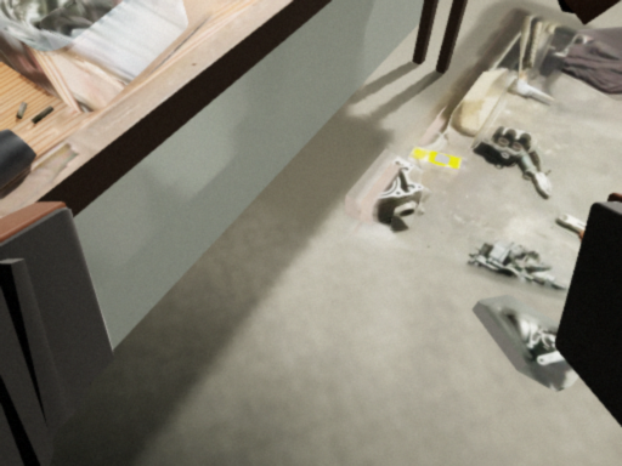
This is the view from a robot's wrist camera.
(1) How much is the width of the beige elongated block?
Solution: 0.085 m
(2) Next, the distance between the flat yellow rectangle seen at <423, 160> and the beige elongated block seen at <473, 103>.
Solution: 0.232 m
